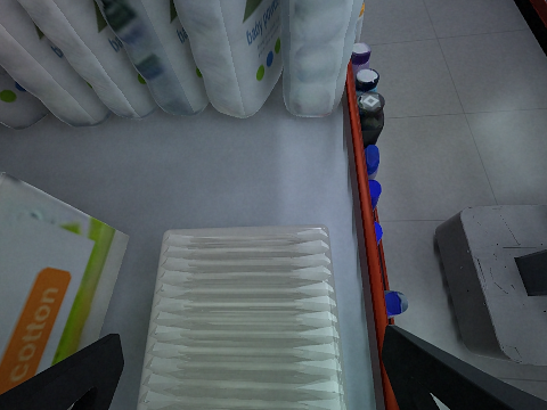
Prompt: Which is nearest the camera out of point (198, 33) and point (390, 154)?
Response: Point (198, 33)

Prompt: Which is nearest the camera out of point (117, 351) and point (259, 9)?
Response: Point (117, 351)

Prompt: Which is nearest the camera out of point (83, 246) and point (535, 111)?
Response: Point (83, 246)

Prompt: In this picture, how far from the camera is point (442, 67)? No need to be exact.
Response: 63 in

